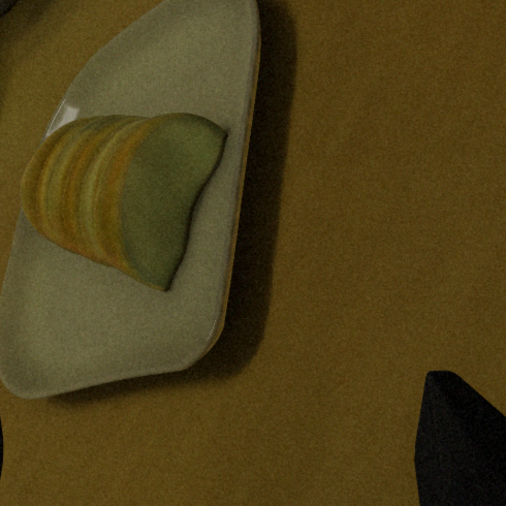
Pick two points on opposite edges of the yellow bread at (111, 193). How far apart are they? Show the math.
True size ≈ 5.1 cm
Opposite edges: (87, 257), (141, 116)
Apparent size = √((141 - 87)² + (257 - 116)²) = 151 px
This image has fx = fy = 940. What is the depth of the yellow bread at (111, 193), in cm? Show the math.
Depth = focal length × true size / apparent size = 940 × 5.1 / 151 = 31.7 cm
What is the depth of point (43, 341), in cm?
34.2
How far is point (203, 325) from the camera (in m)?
0.26
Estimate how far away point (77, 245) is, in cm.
31.1
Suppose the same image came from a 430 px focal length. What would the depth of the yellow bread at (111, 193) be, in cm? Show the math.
Depth = focal length × true size / apparent size = 430 × 5.1 / 151 = 14.5 cm
